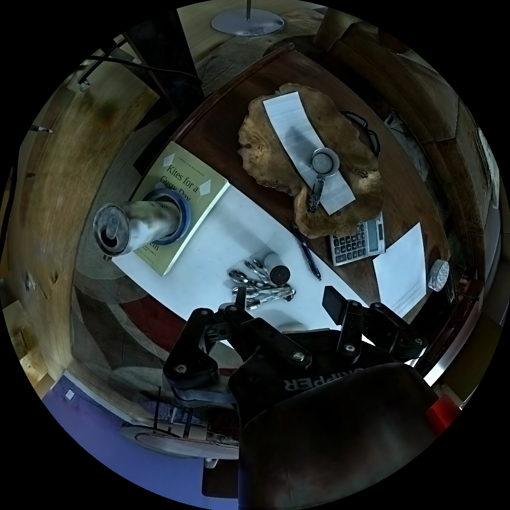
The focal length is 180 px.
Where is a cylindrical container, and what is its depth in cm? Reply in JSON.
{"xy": [277, 265], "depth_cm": 26.5}
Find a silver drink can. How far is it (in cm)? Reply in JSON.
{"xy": [142, 226], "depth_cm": 15.5}
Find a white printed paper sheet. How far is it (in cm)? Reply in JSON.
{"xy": [403, 283], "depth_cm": 38.7}
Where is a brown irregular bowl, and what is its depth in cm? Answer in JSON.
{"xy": [275, 160], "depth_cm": 27.7}
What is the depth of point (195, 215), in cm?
28.3
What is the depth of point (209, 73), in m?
0.525
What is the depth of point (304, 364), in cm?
6.0
